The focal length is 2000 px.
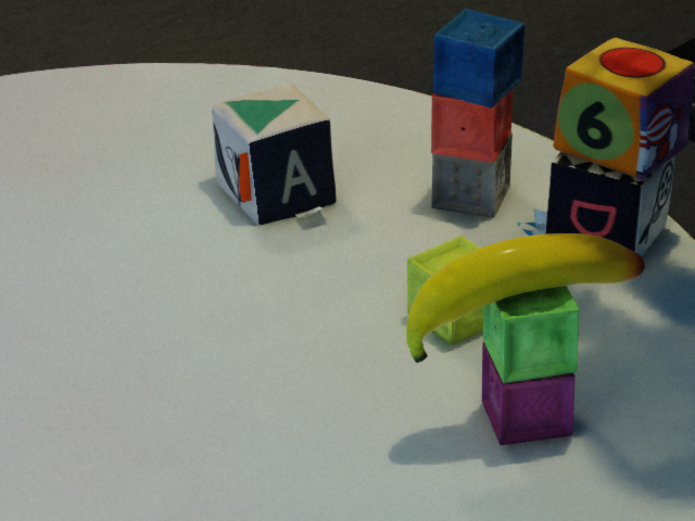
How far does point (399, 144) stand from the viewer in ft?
5.809

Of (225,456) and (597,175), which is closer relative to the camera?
(225,456)

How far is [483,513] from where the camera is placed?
1.352 m

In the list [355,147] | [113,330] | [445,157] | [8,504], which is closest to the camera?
[8,504]

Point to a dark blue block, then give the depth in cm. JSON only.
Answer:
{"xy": [467, 68], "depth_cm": 159.6}

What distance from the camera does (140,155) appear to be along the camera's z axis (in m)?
1.764

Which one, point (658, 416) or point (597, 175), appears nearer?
point (658, 416)

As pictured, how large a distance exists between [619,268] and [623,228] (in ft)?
0.648

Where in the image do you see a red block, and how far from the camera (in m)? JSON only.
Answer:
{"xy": [474, 138], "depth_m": 1.631}

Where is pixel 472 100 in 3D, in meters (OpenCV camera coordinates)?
(0.101, -0.129, 1.608)

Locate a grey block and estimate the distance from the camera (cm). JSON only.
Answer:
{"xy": [476, 195], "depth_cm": 166.2}

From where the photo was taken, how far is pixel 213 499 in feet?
4.496

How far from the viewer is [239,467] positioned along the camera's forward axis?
139.9 centimetres

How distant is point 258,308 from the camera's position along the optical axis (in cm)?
156.2

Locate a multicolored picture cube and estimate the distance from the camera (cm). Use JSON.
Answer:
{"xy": [604, 91], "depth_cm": 153.0}

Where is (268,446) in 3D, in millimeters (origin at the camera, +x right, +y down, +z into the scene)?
(-56, 132, 1418)

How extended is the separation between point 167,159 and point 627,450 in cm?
54.8

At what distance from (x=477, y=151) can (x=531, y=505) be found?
37.9cm

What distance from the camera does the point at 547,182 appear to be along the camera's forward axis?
1.711 meters

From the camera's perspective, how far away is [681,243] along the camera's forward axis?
1627 mm

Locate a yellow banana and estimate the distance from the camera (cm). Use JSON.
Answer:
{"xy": [431, 308], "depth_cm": 135.9}

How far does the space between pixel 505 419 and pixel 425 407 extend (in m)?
0.075
